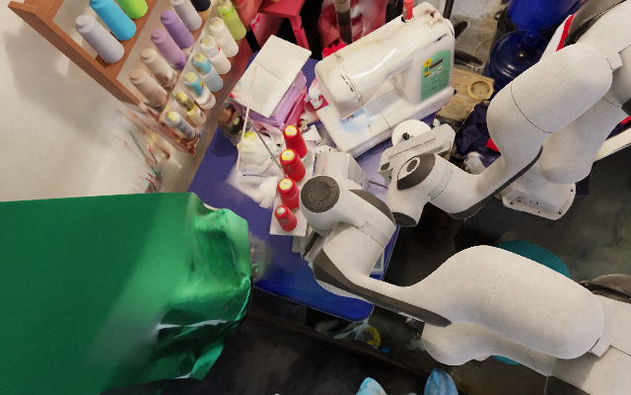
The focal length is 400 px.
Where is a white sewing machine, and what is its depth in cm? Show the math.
Position in the image: (374, 90)
Opposite edges: (320, 119), (454, 41)
Size in pixels = √((454 - 320)² + (119 - 41)²) = 155 px
Physical size ≈ 45.4 cm
Depth = focal length · physical size / size in pixels = 400 · 45.4 / 155 = 117.2 cm
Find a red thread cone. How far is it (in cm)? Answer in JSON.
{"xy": [291, 142], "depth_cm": 112.9}
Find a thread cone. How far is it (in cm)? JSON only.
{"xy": [201, 60], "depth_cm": 129.0}
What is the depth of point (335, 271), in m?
0.671
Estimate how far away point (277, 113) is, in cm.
126.6
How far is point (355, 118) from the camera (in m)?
1.292
